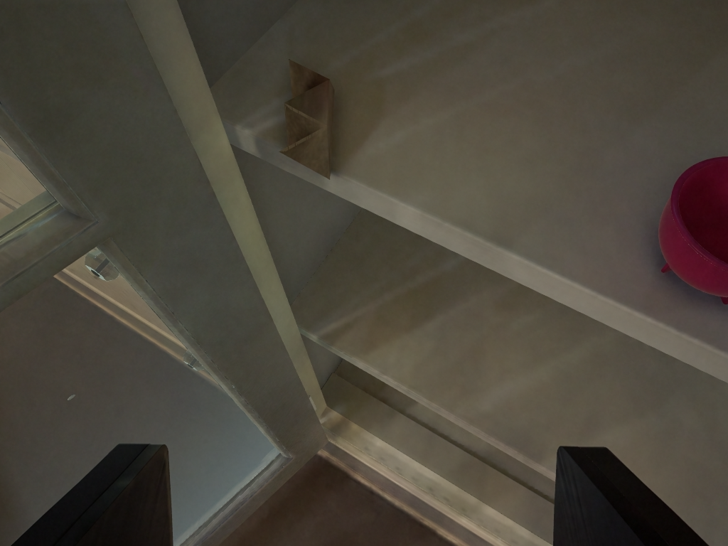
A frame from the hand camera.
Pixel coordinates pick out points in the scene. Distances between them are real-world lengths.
Tell me how far it is between the spot at pixel (674, 359) and the spot at pixel (265, 121). Reply in plain English. The vector from the spot at pixel (674, 359) to the spot at pixel (265, 121) has a length of 436 millimetres.
In the actual world, the spot at pixel (606, 273) is how far from the spot at pixel (705, 259)? Reply in plain English. Going straight from the spot at pixel (606, 273) to the spot at pixel (705, 259) covers 41 millimetres.
So how far away from us is the spot at pixel (705, 484) in this picture? Reply in plain English. In camera coordinates, the spot at pixel (705, 484) has a depth of 463 millimetres.
I want to know how far the spot at pixel (674, 359) is from the camera. Reply in plain English. Along the camera's viewing axis, the spot at pixel (674, 359) is 515 millimetres out.
Can you see whether the spot at pixel (705, 259) or the spot at pixel (559, 287) is farther from the camera? Reply in plain English. Between the spot at pixel (705, 259) and the spot at pixel (559, 287), the object deeper in the scene is the spot at pixel (559, 287).
camera to the spot at pixel (265, 121) distance pls
Reply in plain English. The picture puts the spot at pixel (265, 121) at a depth of 298 millimetres.
